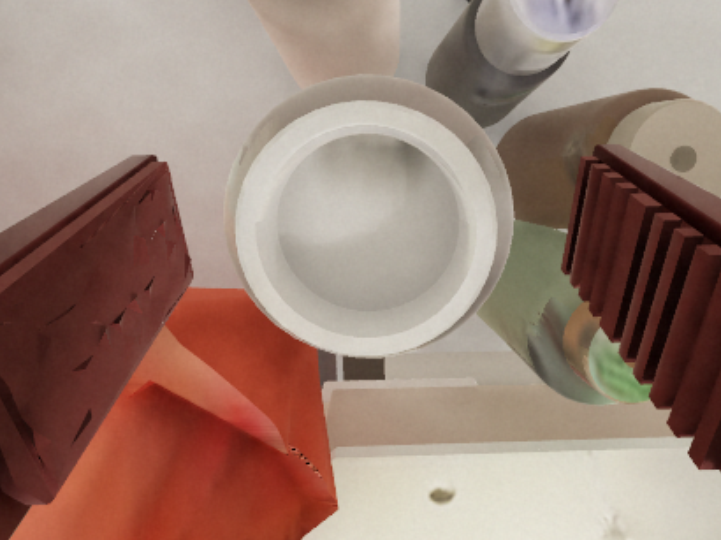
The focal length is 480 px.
Is the robot's tool lined up with the grey thread spool at (558,11), allowing 0.035 m of error?
No.
Horizontal and vertical move so the jaws point at the surface at (633,509)?
0.083 m right, 0.116 m down.
Would a move to the left bring the gripper in line with the surface at (336,459)?
Yes.
Relative to my fingertips, how far to the side is the whitish grey hollow cylinder at (366,213)?
0.002 m left.
find the forward offset of the grey thread spool at (558,11) from the fingertips along the gripper's pointing direction
0.057 m.
